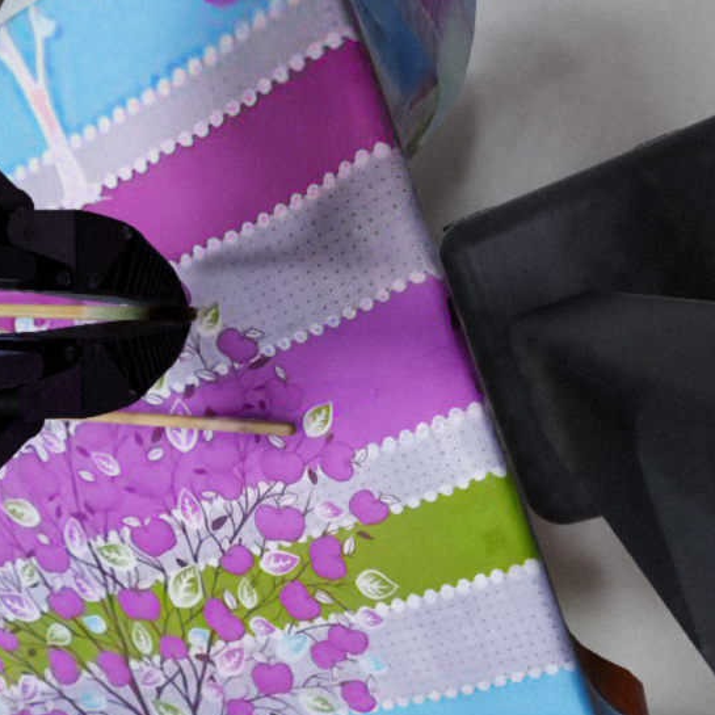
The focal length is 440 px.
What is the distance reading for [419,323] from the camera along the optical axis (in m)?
0.195

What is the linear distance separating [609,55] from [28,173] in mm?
895

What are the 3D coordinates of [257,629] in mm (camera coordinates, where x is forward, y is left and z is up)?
(241, 54, -147)

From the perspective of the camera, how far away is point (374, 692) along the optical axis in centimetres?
23.6

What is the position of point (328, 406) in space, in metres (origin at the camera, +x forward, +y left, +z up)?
(0.210, 0.014, -0.023)

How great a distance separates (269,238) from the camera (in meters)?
0.199

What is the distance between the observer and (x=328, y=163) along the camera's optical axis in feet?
0.619

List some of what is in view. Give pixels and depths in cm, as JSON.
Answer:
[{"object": "wooden chopstick", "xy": [99, 311], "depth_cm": 18.0}]

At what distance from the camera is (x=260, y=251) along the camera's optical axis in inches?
7.91

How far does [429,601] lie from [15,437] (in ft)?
0.639

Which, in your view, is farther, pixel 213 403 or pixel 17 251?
pixel 213 403

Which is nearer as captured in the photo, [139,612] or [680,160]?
[139,612]

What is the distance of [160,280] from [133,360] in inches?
1.27

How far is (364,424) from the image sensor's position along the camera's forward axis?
0.209 m

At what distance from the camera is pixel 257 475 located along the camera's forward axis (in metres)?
0.223

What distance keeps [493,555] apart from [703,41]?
93.3 centimetres

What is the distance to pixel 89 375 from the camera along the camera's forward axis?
120 mm
